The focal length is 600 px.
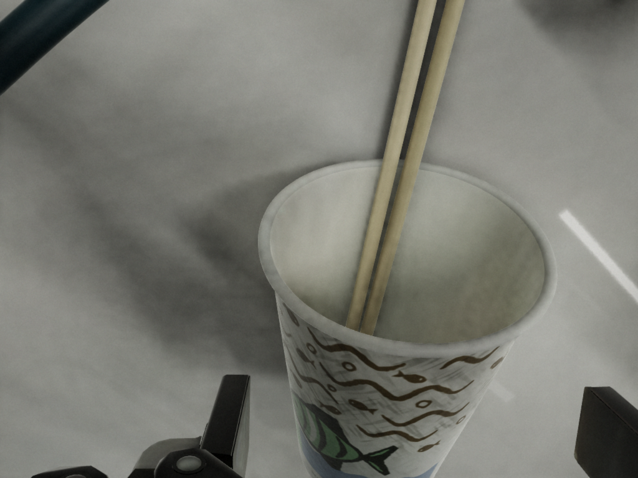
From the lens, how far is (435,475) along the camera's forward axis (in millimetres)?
315

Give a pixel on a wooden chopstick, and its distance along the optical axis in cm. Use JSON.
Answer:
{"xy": [391, 246], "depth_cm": 22.4}

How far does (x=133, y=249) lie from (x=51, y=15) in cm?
14.1

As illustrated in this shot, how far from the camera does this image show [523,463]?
1.021 ft

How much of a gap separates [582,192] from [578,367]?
93 mm

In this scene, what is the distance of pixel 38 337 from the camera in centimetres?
25.9

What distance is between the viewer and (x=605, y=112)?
0.21m

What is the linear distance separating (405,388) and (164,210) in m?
0.11

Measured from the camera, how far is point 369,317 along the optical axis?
9.49 inches

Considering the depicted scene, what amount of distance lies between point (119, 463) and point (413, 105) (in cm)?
23.1

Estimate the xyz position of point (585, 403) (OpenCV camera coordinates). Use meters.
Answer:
(0.068, 0.042, 0.153)

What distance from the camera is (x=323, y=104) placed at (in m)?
0.20

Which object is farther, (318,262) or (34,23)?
(318,262)

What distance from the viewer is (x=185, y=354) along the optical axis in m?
0.27

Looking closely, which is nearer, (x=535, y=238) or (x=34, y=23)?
(x=34, y=23)

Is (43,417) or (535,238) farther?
(43,417)

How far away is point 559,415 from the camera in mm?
291

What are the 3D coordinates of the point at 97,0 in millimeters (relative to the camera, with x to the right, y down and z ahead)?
(-39, -42, 107)
